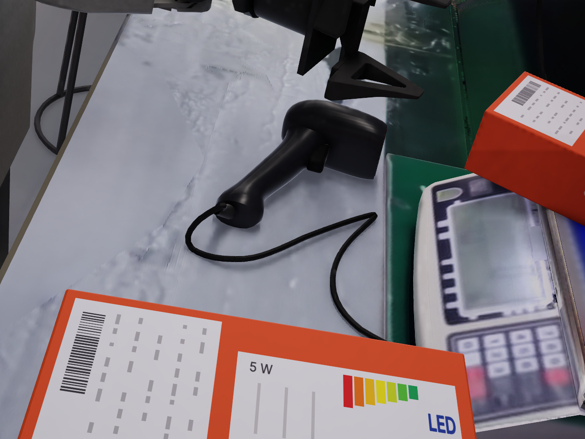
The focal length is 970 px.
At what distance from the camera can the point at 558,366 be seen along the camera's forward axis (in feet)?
2.16

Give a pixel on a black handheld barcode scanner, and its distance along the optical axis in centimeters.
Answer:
[339,143], 92.7 centimeters

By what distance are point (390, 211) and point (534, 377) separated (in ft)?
0.95

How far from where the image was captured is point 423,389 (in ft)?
1.42

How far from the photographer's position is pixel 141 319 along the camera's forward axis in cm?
43.3

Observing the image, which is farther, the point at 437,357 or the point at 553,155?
the point at 553,155

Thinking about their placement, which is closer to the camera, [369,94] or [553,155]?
[553,155]

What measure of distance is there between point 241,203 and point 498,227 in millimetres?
218

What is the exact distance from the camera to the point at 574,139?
753 mm

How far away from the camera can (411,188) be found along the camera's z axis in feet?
3.12

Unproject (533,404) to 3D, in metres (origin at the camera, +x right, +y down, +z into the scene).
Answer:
(0.158, 0.122, 0.638)

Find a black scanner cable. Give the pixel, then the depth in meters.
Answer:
(207, 256), 0.818 meters

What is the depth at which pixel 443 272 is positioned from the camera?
0.77 meters

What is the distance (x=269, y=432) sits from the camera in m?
0.40

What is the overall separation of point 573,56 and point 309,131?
58.1cm

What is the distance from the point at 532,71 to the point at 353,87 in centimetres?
54.9

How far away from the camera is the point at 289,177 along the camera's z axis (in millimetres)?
896

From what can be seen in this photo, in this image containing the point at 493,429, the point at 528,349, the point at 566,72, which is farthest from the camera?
the point at 566,72

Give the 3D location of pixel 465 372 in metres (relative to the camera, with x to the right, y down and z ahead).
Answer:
(0.079, 0.070, 0.446)

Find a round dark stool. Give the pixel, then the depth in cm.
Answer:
(70,93), 207.5 cm
